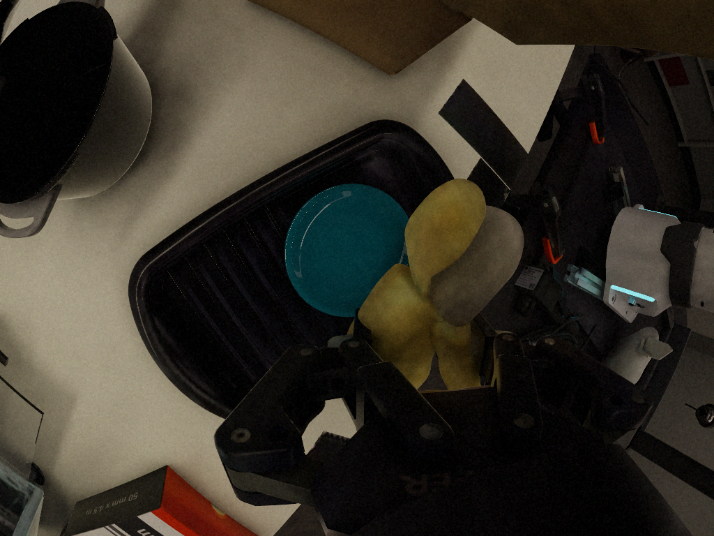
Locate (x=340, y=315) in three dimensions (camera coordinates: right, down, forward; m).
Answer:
(-0.012, 0.036, 0.244)

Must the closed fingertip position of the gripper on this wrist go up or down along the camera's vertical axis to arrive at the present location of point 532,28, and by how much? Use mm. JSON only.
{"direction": "up", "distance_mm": 124}

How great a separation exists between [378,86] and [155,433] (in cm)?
35.0

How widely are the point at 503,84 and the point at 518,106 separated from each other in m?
0.028

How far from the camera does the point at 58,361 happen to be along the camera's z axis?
0.185m

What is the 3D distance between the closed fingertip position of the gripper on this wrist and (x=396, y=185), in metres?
0.122

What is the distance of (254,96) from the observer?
0.673 feet

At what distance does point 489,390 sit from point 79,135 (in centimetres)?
28.9

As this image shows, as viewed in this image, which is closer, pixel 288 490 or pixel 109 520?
pixel 288 490

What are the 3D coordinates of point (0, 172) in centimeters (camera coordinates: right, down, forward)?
(-21.5, -5.7, 10.5)

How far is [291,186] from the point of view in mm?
207

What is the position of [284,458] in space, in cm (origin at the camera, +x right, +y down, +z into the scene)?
(-1.8, 4.8, 7.1)

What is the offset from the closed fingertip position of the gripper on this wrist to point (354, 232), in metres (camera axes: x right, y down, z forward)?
(-0.033, -0.055, 0.068)

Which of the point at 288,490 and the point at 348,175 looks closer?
the point at 288,490

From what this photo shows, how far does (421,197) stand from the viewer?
0.251 metres

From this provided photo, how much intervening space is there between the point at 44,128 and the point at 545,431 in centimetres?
33.6

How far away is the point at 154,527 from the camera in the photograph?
0.181 m

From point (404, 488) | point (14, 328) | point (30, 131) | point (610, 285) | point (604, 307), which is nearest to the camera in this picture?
point (404, 488)

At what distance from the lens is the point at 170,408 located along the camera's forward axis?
22.6 centimetres

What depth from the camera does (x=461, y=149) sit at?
26.7cm

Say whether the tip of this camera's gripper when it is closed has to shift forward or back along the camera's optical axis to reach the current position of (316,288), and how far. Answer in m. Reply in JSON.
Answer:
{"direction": "forward", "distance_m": 0.066}

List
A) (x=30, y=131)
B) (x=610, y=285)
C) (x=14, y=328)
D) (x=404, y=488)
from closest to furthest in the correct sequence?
(x=404, y=488) < (x=30, y=131) < (x=14, y=328) < (x=610, y=285)

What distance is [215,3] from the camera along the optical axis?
0.176 meters

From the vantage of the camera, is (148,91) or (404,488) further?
(148,91)

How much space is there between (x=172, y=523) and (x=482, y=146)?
43.8 cm

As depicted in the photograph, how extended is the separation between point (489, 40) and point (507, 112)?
80 mm

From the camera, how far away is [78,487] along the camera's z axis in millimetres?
200
